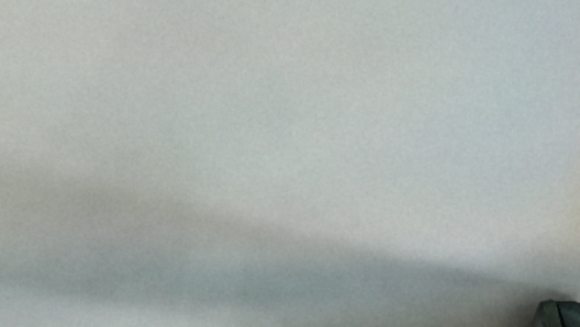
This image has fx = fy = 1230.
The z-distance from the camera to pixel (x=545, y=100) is 7.6 cm.
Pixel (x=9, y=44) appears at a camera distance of 7.2 cm.
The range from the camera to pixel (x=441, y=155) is 7.9 cm.
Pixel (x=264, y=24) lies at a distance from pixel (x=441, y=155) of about 1.5 cm.
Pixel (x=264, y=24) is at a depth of 7.1 cm.
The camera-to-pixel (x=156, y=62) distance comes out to 7.3 cm.
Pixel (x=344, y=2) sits 7.0 cm from the camera.
